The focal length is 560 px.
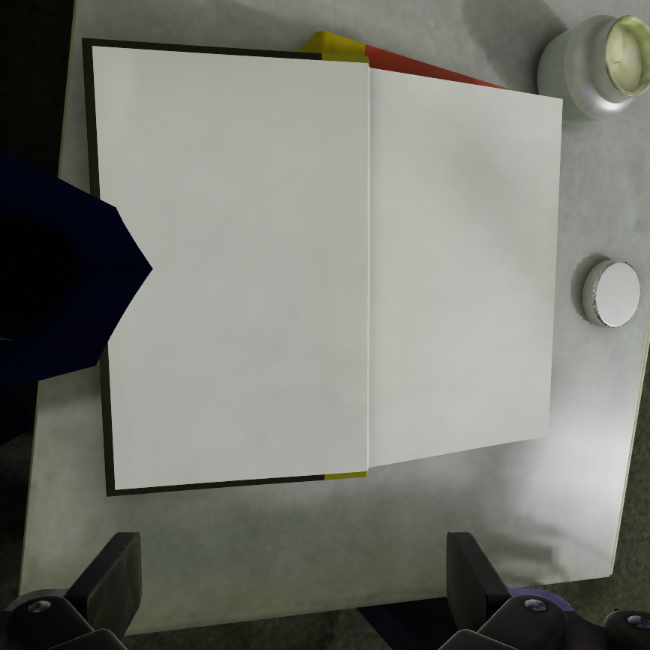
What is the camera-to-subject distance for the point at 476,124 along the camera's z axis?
35.8 centimetres

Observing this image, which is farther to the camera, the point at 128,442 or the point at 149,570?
the point at 149,570

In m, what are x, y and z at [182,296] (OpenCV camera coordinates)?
(-0.078, -0.015, 0.306)

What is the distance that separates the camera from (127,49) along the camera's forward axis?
11.43 inches

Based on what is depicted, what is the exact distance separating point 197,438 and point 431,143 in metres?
0.22

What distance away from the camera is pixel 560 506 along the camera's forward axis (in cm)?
53.8

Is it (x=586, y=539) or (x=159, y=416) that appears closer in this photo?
(x=159, y=416)

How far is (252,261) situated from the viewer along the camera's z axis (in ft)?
1.02

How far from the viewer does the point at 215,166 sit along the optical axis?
11.98 inches

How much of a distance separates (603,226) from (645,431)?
930 mm

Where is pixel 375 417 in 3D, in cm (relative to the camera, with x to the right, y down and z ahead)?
(3.1, 5.7, 34.2)

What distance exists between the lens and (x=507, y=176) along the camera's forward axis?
372mm

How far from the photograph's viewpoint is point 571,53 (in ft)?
1.46

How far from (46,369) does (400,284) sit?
1.086 ft

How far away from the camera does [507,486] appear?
0.51 meters

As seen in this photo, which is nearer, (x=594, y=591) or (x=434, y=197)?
(x=434, y=197)

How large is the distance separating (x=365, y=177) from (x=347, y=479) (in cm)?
23.5
